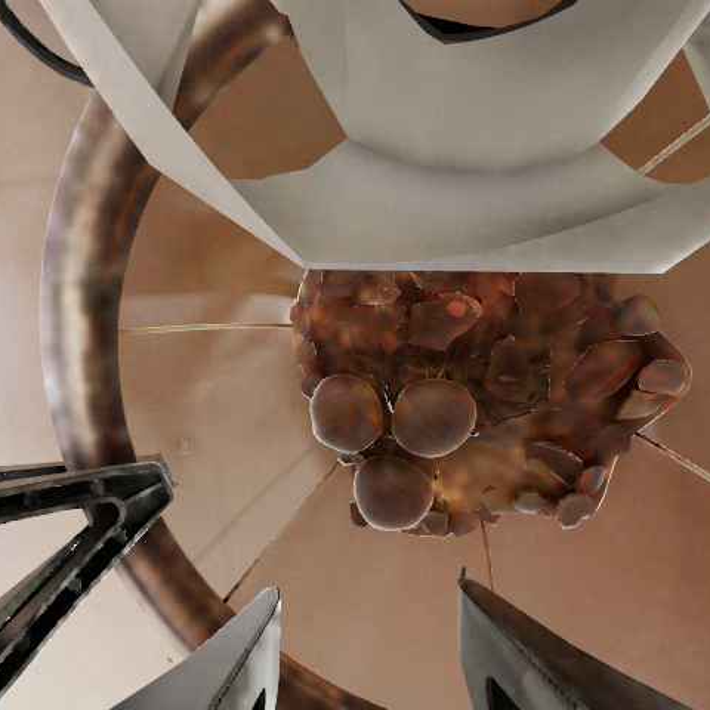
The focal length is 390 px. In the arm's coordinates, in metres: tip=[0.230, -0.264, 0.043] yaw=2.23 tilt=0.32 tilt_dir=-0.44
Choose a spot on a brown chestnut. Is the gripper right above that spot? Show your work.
Brown chestnut: at (394, 485)
Going straight down, the gripper lands at: (401, 493)
Offset right in the image ≈ -0.003 m
Offset up in the image ≈ 0.002 m
Image right, in the arm's axes = (cos(yaw), sin(yaw)) = (cos(2.23), sin(2.23)) = (-0.612, 0.790)
Image up, in the arm's axes = (-sin(yaw), cos(yaw)) = (-0.790, -0.612)
Move = offset right × image right + offset up × image up = -0.003 × (-0.612, 0.790) + 0.002 × (-0.790, -0.612) = (0.000, -0.004) m
Target = tip + move = (0.230, -0.264) + (0.000, -0.004) = (0.230, -0.268) m
Length of the move = √(0.000² + (-0.004)²) = 0.004 m
Lined up (within 0.02 m)? 0.004 < 0.02, so yes
